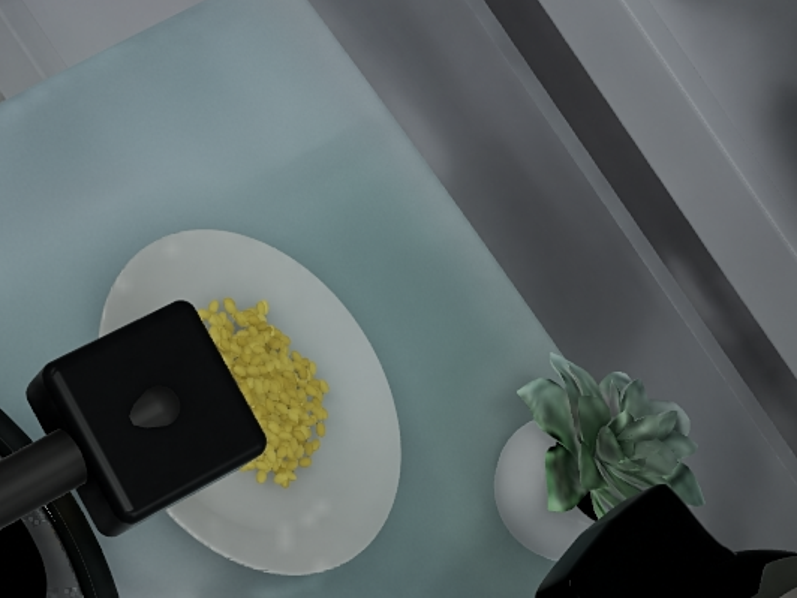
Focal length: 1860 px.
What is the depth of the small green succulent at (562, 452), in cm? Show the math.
Physical span ~ 9.3 cm
Edges: (494, 478), (681, 408)
Span in the image = sqrt((681 - 494)**2 + (478 - 408)**2) = 200 px
Depth = focal length * physical span / span in the image = 1860 * 9.3 / 200 = 86.5 cm
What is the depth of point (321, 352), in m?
0.806
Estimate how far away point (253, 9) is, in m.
0.898
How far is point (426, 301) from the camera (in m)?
0.881
